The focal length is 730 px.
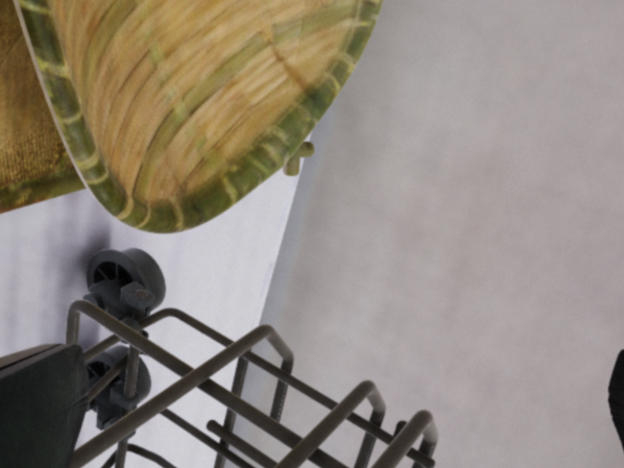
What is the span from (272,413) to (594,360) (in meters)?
0.22

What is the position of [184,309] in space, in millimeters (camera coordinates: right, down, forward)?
(-70, 41, 398)

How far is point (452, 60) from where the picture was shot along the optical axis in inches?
16.26

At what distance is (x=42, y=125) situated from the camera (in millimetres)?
234

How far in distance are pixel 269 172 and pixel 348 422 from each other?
284 mm

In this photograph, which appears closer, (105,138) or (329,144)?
(105,138)

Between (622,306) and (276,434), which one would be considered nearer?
(276,434)

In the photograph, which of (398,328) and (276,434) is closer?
(276,434)

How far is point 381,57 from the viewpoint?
435mm

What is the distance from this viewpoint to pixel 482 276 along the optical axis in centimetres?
43.7

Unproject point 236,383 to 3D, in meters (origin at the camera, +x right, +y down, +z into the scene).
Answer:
(-0.031, 0.060, 0.294)

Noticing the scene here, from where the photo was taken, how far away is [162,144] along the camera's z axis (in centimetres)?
25.0

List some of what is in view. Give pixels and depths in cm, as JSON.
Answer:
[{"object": "wire dish rack", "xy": [120, 391], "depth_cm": 30.7}]

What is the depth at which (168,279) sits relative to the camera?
0.37m

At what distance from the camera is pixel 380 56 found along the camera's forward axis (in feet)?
1.43

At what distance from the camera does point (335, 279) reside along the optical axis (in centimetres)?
49.3

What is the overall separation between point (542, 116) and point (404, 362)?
0.18 meters

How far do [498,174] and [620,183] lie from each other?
0.213ft
